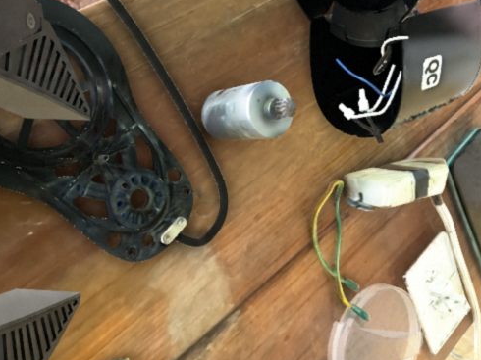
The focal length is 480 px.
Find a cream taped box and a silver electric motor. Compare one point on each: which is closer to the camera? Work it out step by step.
Cream taped box: at (405, 173), depth ≈ 40.4 cm
Silver electric motor: at (247, 120), depth ≈ 29.1 cm
Depths: 29.1 < 40.4
Answer: silver electric motor
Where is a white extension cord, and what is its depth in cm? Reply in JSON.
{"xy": [473, 298], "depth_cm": 54.0}
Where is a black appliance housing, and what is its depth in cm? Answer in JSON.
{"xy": [350, 51], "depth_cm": 41.6}
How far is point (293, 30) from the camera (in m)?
0.383
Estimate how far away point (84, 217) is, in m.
0.291
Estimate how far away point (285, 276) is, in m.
0.396
